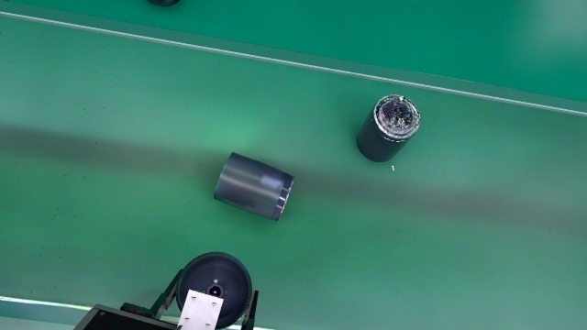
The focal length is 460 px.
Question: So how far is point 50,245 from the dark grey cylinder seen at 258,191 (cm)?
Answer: My estimate is 28.1 centimetres.

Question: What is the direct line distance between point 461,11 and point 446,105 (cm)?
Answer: I get 18.8 centimetres.

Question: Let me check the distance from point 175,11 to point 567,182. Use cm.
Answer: I get 67.7 centimetres.

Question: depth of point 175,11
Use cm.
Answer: It's roughly 72.8 centimetres from the lens.

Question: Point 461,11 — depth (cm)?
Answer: Estimated at 80.0 centimetres.

